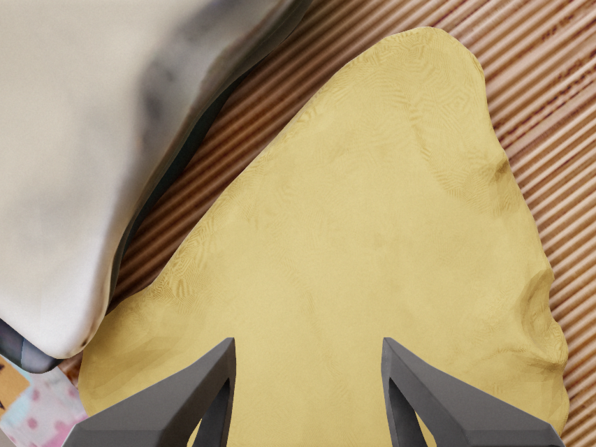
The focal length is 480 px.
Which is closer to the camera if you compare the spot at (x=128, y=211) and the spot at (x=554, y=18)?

The spot at (x=128, y=211).

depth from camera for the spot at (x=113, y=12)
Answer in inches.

8.4 inches.

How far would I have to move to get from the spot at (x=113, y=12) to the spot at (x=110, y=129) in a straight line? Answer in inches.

2.0 inches.

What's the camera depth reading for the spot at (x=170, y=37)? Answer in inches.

8.5 inches.

